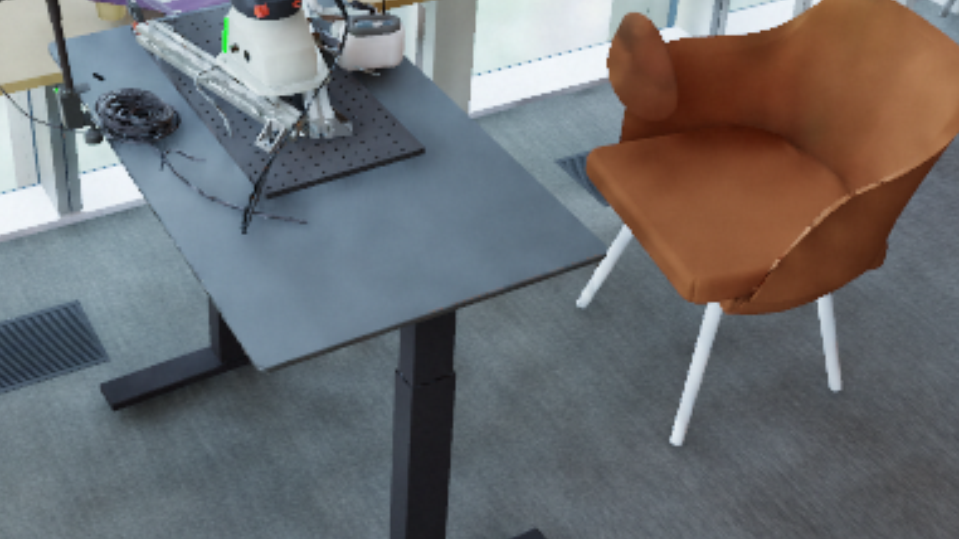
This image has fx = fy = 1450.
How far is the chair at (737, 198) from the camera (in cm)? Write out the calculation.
Physical size ≈ 60.6 cm
Endpoints: (619, 142), (878, 266)
Apparent size = √((878 - 619)² + (266 - 142)²) = 287 px
Distance = focal length · physical size / apparent size = 1450 · 60.6 / 287 = 306.2 cm
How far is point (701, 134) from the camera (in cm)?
326.5
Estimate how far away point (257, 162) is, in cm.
243.8
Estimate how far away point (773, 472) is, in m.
2.995
